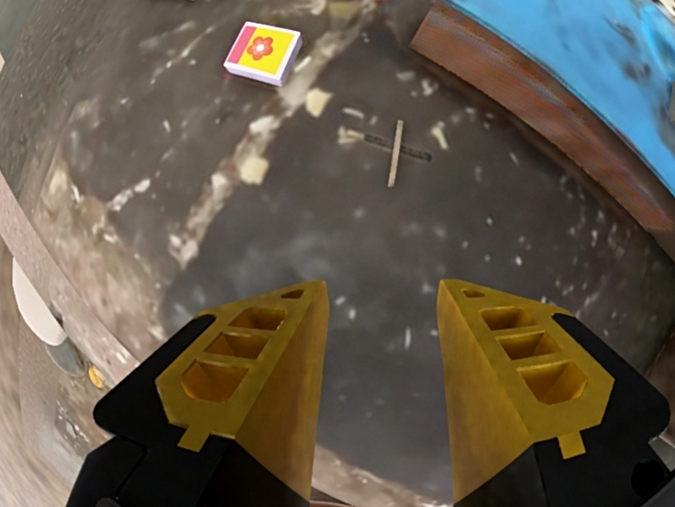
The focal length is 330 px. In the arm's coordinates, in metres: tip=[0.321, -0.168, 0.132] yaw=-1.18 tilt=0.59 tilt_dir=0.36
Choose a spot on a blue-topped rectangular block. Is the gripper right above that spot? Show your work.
Blue-topped rectangular block: pixel (608, 86)
Spot straight below the gripper: (378, 269)
Offset right in the image ≈ 0.096 m
Offset up in the image ≈ 0.073 m
Image right, in the arm's axes = (cos(yaw), sin(yaw)) = (cos(-1.18), sin(-1.18)) = (0.381, -0.925)
Image up, in the arm's axes = (-sin(yaw), cos(yaw)) = (0.925, 0.381)
Move = offset right × image right + offset up × image up = 0.096 × (0.381, -0.925) + 0.073 × (0.925, 0.381) = (0.104, -0.061) m
Target = tip + move = (0.321, -0.168) + (0.104, -0.061) = (0.425, -0.229) m
Length of the move = √(0.104² + (-0.061)²) = 0.121 m
Lined up (within 0.02 m)? 0.121 ≥ 0.02, so no
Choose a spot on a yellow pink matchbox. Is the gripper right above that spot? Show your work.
Yellow pink matchbox: pixel (252, 57)
Spot straight below the gripper: (378, 269)
Offset right in the image ≈ -0.061 m
Offset up in the image ≈ 0.104 m
Image right, in the arm's axes = (cos(yaw), sin(yaw)) = (cos(-1.18), sin(-1.18)) = (0.381, -0.925)
Image up, in the arm's axes = (-sin(yaw), cos(yaw)) = (0.925, 0.381)
Move = offset right × image right + offset up × image up = -0.061 × (0.381, -0.925) + 0.104 × (0.925, 0.381) = (0.073, 0.096) m
Target = tip + move = (0.321, -0.168) + (0.073, 0.096) = (0.394, -0.072) m
Length of the move = √(0.073² + 0.096²) = 0.121 m
Lined up (within 0.02 m)? 0.121 ≥ 0.02, so no
